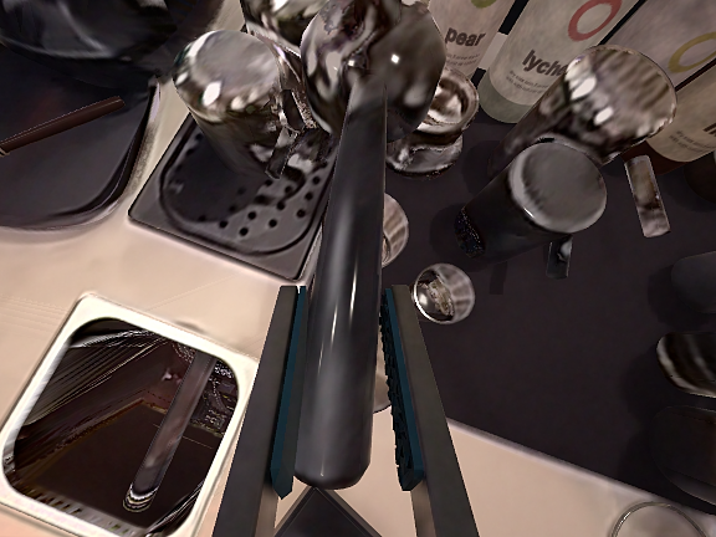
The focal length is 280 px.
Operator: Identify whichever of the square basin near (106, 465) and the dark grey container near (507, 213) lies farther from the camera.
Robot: the square basin
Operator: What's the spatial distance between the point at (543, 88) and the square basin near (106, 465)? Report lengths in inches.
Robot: 21.2 inches
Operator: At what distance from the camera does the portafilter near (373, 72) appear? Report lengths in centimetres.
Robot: 11.7 centimetres
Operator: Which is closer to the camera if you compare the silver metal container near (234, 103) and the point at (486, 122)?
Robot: the silver metal container near (234, 103)
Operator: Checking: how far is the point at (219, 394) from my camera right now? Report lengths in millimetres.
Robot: 356 millimetres
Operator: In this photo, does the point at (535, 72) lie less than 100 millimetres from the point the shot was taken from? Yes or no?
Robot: no
